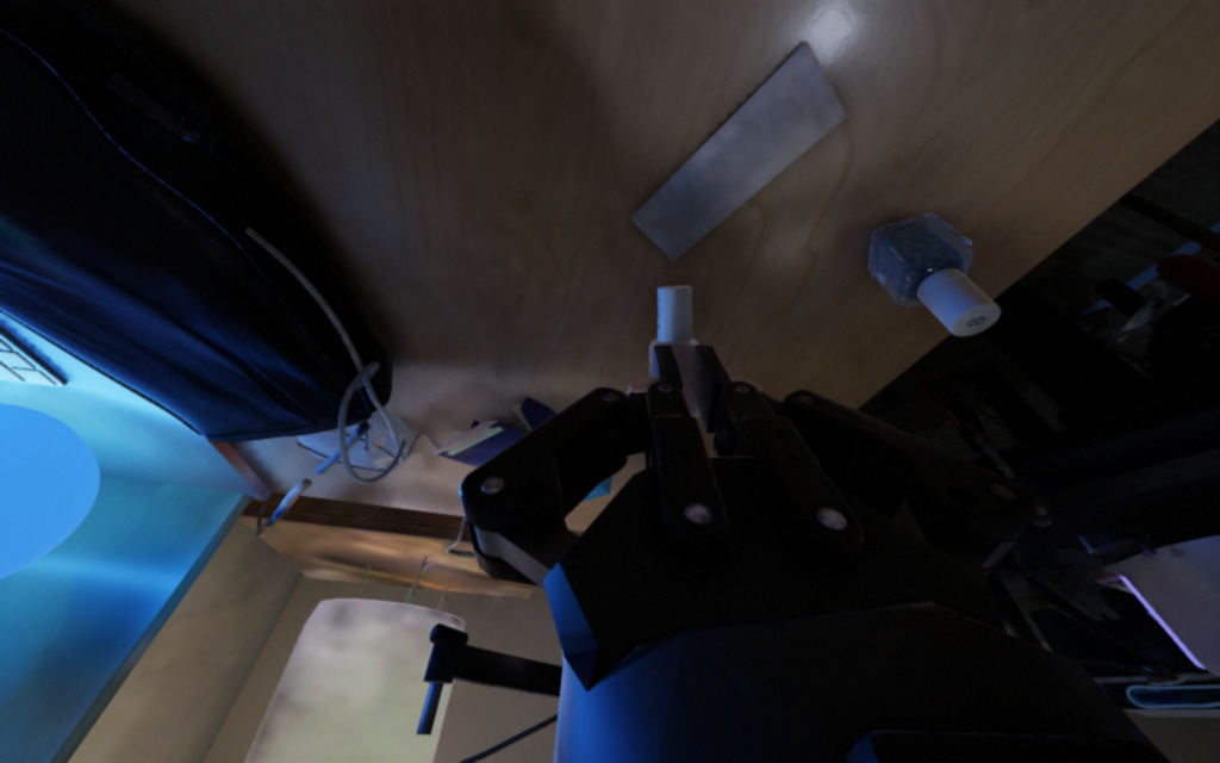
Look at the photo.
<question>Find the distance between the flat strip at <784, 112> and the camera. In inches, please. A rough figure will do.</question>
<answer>6 inches</answer>
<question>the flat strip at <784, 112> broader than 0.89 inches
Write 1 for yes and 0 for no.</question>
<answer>1</answer>
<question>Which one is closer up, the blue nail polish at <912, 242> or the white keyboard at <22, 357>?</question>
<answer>The blue nail polish</answer>
